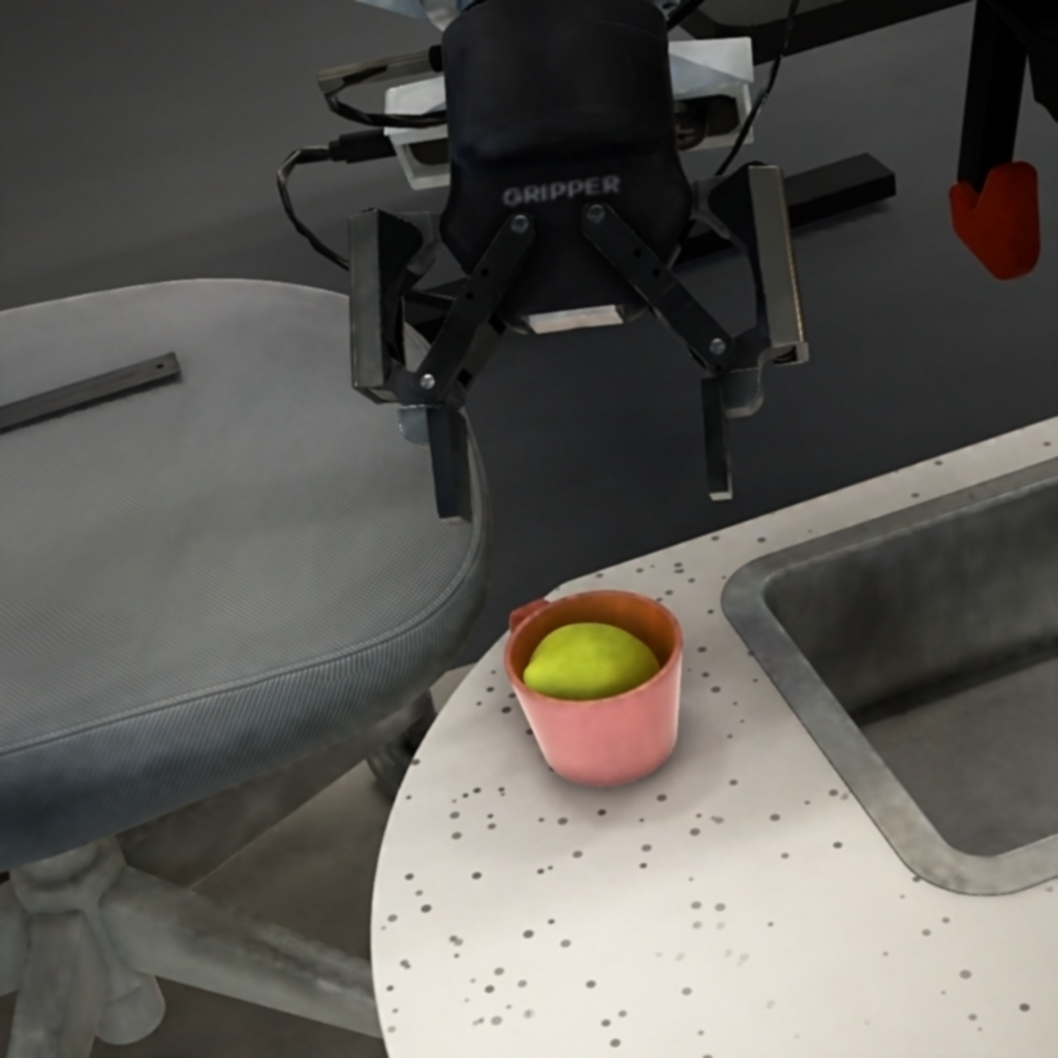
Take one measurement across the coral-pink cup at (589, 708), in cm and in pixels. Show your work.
Real size ≈ 6.5 cm
Opposite edges: (584, 784), (597, 591)
Size in the image = √((597 - 584)² + (784 - 591)²) = 193 px
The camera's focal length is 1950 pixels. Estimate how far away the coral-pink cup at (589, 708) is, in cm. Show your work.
Depth = focal length · real size / size in the image = 1950 · 6.5 / 193 = 65.7 cm
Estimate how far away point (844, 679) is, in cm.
73.4
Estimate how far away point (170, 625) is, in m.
0.912
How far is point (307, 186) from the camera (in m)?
2.410
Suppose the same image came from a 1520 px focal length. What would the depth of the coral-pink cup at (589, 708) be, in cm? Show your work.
Depth = focal length · real size / size in the image = 1520 · 6.5 / 193 = 51.2 cm
